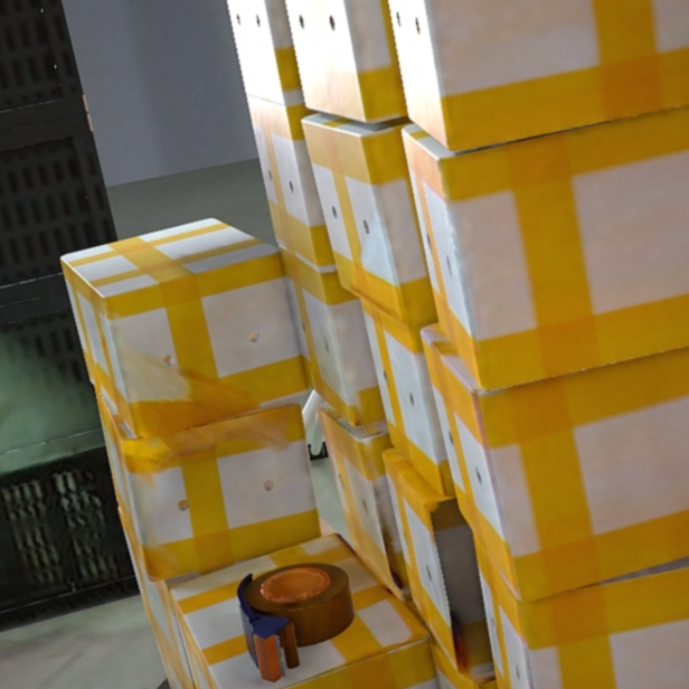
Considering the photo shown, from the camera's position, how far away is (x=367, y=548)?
1717 millimetres

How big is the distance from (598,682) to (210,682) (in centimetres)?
51.4

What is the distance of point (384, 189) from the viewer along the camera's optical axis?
4.238ft

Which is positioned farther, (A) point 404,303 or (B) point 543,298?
(A) point 404,303

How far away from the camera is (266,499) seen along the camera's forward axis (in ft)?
5.81

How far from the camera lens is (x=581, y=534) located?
1146 mm

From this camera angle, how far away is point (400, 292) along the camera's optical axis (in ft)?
4.33

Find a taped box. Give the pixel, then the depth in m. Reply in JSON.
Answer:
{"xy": [194, 364], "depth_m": 1.715}

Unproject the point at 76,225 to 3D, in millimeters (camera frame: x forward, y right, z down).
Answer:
(2465, -447, -199)

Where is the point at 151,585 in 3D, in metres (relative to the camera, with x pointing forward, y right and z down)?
(1.928, -0.252, 0.315)

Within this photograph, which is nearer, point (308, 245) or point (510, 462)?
point (510, 462)

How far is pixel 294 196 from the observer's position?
5.118ft

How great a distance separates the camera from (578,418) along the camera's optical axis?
3.682 ft

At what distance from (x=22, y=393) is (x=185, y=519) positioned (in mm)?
849

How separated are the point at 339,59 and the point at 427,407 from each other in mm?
323

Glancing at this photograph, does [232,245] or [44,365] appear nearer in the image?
[232,245]

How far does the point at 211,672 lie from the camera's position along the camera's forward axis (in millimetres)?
1522

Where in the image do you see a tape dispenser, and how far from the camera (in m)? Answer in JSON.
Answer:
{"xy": [298, 617], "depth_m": 1.515}

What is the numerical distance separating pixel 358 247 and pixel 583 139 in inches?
15.31
